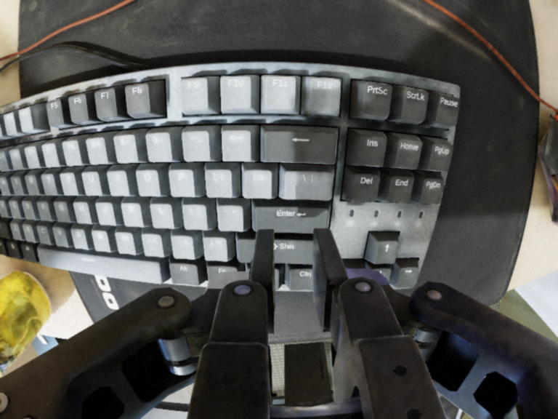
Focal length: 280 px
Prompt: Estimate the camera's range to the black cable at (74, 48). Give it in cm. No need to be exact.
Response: 12cm.

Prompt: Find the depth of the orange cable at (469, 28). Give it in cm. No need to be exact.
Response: 12cm.

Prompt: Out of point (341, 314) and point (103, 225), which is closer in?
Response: Point (341, 314).

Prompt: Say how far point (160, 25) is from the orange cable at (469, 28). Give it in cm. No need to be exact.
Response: 19cm.

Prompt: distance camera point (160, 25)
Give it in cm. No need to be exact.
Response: 13cm.

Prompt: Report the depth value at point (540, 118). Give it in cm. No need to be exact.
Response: 15cm.

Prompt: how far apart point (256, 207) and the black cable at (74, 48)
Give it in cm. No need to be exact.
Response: 16cm.

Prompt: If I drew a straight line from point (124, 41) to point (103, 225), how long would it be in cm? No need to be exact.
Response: 12cm.

